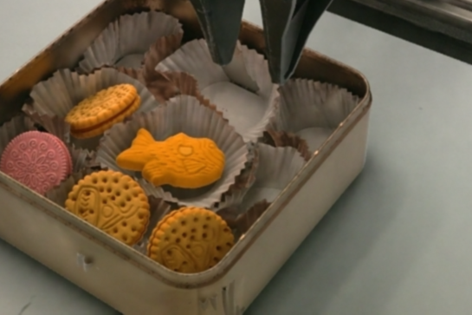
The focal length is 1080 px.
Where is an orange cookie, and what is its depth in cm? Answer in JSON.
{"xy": [98, 107], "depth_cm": 66.0}
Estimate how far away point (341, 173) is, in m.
0.627
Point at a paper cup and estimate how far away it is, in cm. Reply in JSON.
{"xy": [158, 30], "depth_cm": 72.4}
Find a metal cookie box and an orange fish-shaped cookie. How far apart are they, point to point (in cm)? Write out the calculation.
Metal cookie box: at (345, 148), depth: about 61.6 cm
Orange fish-shaped cookie: at (154, 159), depth: about 63.6 cm
Offset across the image: about 11.0 cm
Depth offset = 63.6 - 61.6 = 2.0 cm
Distance = sqrt(offset across the image^2 + depth offset^2) = sqrt(11.0^2 + 2.0^2) = 11.2 cm
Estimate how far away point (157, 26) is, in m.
0.723
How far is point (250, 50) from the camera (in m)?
0.683
